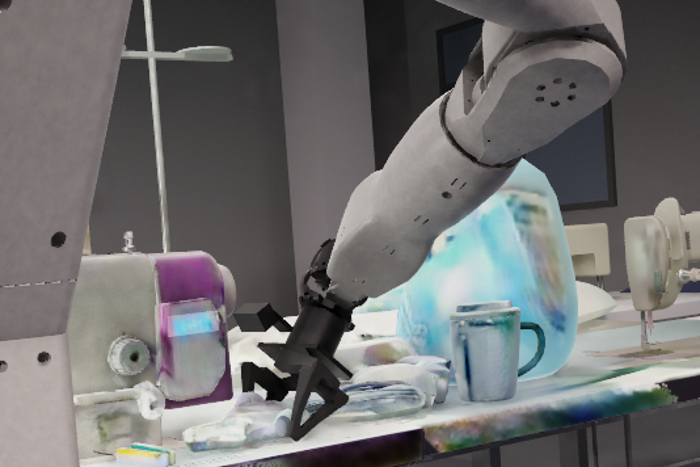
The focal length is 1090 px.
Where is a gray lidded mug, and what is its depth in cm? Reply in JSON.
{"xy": [481, 353], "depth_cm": 136.4}
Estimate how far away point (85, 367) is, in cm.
118.4
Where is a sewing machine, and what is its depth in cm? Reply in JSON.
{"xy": [678, 238], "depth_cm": 170.1}
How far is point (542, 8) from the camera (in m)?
0.839
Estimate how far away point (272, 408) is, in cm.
123.0
